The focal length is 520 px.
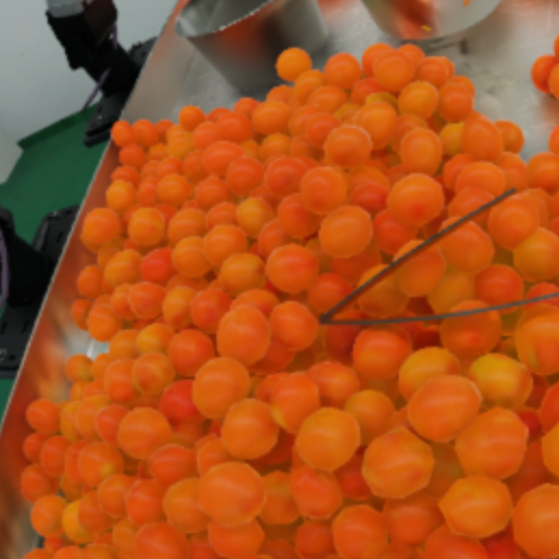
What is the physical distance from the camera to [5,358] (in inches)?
18.19

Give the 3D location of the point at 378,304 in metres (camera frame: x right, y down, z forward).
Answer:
(0.051, 0.013, 0.268)

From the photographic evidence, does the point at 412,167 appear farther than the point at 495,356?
Yes

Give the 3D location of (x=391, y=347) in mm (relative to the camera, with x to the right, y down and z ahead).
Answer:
(54, 33, 247)

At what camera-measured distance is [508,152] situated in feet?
0.996

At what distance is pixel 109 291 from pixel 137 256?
0.046 metres

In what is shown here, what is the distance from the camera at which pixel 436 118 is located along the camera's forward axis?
1.163ft

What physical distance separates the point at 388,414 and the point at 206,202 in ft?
0.690

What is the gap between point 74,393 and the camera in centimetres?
38.1

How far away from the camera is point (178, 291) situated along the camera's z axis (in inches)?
13.18

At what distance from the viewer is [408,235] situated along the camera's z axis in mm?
286

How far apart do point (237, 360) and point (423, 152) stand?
167 mm

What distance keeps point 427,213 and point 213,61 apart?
1.090 ft

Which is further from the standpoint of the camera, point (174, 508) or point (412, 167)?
point (412, 167)

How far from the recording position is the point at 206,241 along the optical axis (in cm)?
33.9

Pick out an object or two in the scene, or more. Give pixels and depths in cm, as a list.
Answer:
- orange ball [219, 388]: 25.9 cm

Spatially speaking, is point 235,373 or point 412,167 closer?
point 235,373

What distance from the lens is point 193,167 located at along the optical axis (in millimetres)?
434
